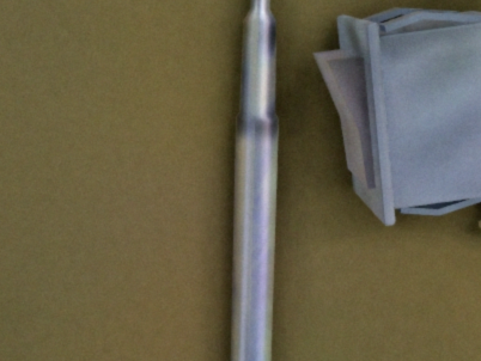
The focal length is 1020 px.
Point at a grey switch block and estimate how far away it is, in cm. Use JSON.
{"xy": [406, 108], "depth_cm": 15.0}
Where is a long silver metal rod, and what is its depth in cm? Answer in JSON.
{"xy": [257, 169], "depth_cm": 16.9}
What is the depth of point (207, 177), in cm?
17.7
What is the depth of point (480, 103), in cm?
15.0
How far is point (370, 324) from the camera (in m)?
0.183
